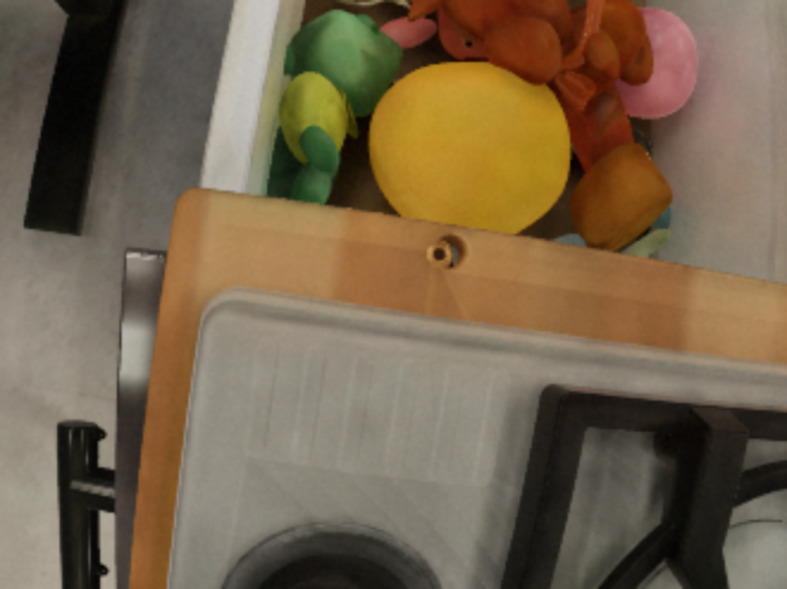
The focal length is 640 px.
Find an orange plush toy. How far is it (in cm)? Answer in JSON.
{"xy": [525, 22], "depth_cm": 16.9}
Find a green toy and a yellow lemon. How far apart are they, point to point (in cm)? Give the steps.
Green toy: pixel (311, 132), depth ≈ 18.3 cm
Yellow lemon: pixel (482, 137), depth ≈ 16.8 cm
Gap in the image plane ≈ 4.7 cm
Depth gap = 18.3 - 16.8 = 1.5 cm
Distance = √(gap in the image plane² + depth gap²) = √(4.7² + 1.5²) = 4.9 cm
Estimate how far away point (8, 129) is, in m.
0.73
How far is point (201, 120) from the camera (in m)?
0.73
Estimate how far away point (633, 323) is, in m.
0.14
